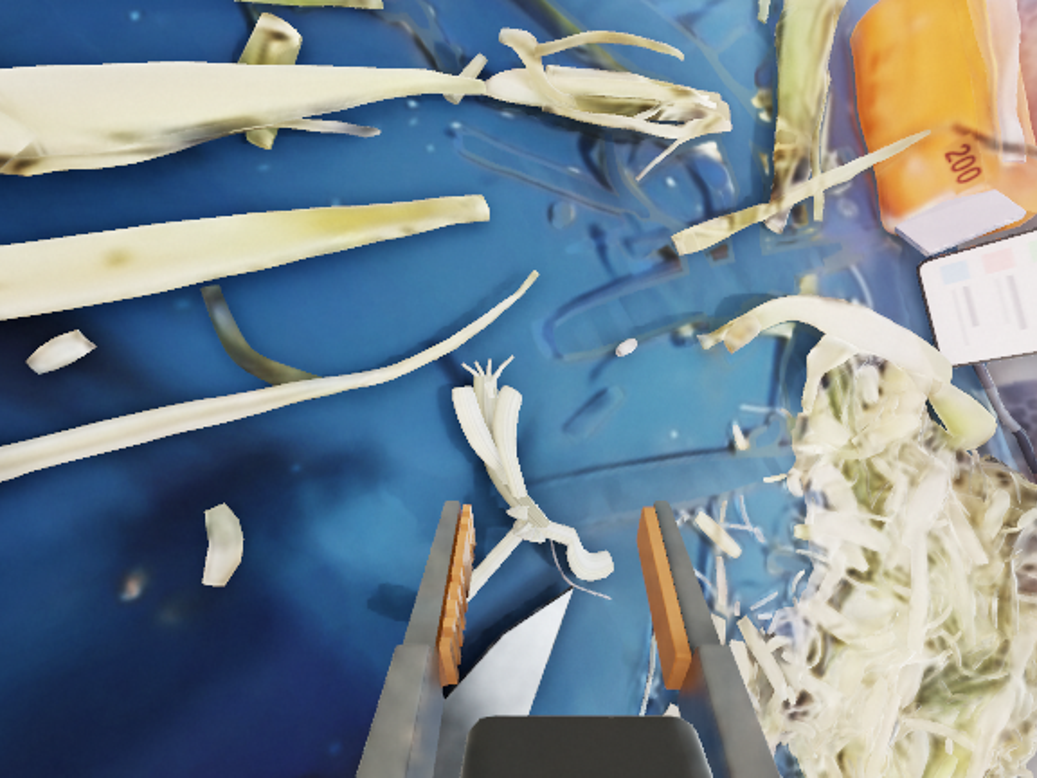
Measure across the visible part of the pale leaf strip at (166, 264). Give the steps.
Physical span ≈ 2.1 cm
Edges: (160, 223), (171, 289)
Span in the image = √((171 − 160)² + (289 − 223)²) = 67 px
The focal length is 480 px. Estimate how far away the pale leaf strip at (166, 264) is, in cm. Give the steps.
Distance from the camera = focal length × physical span / span in the image = 480 × 2.1 / 67 = 15.0 cm
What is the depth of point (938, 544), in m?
0.275
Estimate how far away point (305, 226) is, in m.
0.168
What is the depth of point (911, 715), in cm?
25.4
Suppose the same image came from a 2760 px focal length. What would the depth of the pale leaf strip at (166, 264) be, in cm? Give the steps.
Distance from the camera = focal length × physical span / span in the image = 2760 × 2.1 / 67 = 86.5 cm
